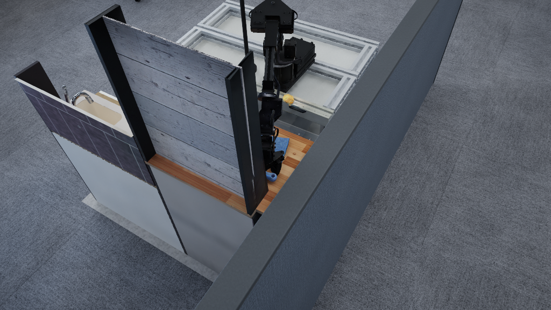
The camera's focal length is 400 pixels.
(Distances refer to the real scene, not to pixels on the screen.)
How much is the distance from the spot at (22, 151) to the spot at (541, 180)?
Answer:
approx. 2.34 m
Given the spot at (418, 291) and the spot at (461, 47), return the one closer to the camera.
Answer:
the spot at (418, 291)
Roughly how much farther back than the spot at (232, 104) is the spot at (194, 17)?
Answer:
approx. 1.91 m
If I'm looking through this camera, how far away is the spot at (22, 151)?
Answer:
approx. 1.89 m
